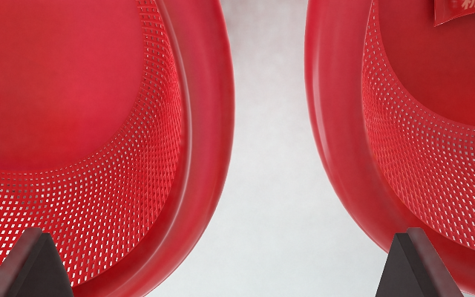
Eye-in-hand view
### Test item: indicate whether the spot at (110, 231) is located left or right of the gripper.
Left

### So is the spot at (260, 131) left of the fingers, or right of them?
Right

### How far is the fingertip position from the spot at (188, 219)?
9.2 centimetres

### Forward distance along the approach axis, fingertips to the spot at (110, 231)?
11.6 centimetres

